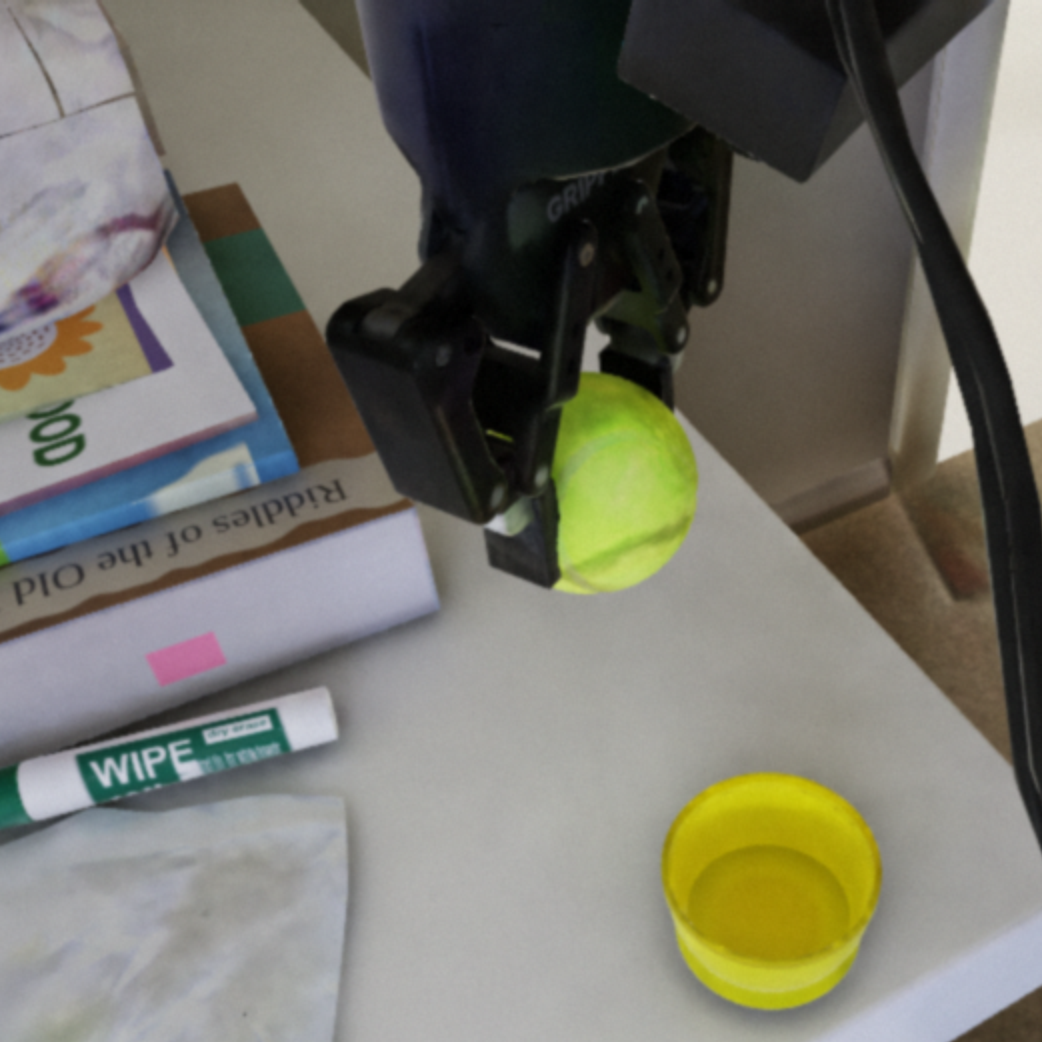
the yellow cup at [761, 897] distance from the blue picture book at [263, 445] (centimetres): 22.0
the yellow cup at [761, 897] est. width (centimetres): 5.8
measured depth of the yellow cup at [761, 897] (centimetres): 36.9
